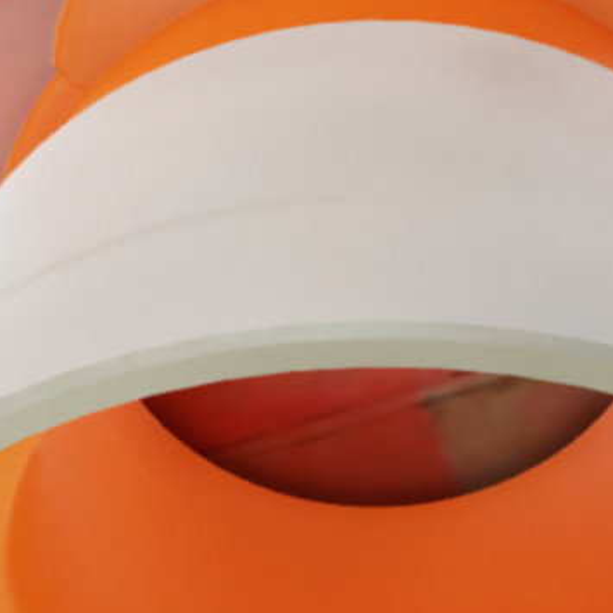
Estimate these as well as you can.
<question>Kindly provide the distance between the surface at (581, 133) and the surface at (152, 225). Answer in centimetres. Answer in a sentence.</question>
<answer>The distance separating the surface at (581, 133) and the surface at (152, 225) is roughly 2.8 cm.</answer>
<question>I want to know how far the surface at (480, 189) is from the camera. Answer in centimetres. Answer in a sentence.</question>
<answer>From the lens, the surface at (480, 189) is about 7.1 cm away.</answer>
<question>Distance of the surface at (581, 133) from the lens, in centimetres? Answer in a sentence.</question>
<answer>Looking through the camera, the surface at (581, 133) is about 8.1 cm away.</answer>
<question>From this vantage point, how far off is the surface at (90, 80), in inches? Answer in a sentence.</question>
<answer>The surface at (90, 80) is at a depth of 4.9 in.</answer>
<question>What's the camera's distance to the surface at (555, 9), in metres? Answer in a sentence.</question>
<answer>The range from the camera to the surface at (555, 9) is 0.116 m.</answer>
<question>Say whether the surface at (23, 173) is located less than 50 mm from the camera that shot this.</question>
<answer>No.</answer>
